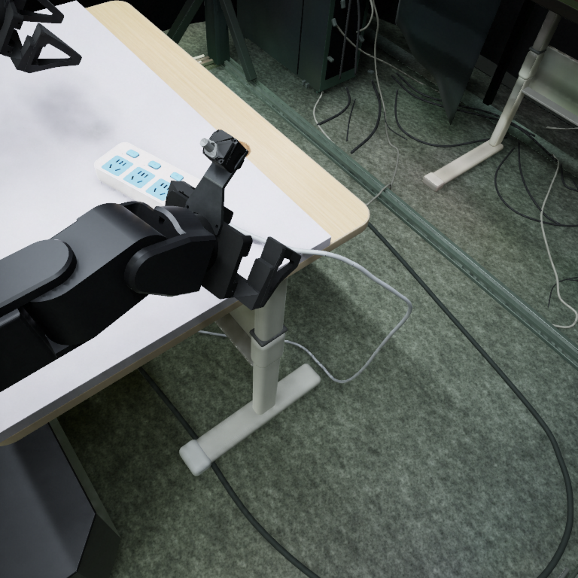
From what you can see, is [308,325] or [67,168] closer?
[67,168]

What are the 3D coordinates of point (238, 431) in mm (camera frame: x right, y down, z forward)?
(-115, 327, 1199)

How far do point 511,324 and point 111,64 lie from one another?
118.5cm

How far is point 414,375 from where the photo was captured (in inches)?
53.07

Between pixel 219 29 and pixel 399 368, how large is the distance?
1425mm

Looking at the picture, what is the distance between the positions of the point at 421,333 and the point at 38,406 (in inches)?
41.82

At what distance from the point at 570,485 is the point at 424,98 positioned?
1485 millimetres

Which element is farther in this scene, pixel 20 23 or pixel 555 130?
pixel 555 130

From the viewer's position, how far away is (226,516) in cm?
112.1

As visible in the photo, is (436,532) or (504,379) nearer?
(436,532)

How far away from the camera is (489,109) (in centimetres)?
205.0

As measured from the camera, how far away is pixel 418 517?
1.145 meters

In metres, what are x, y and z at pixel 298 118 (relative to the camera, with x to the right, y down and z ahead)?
(0.034, -0.617, 1.896)

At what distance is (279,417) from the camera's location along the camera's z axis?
1259 mm

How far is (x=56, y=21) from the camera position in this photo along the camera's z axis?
80.9 cm

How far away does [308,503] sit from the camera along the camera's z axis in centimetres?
114.8

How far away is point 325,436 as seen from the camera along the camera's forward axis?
1.238 metres
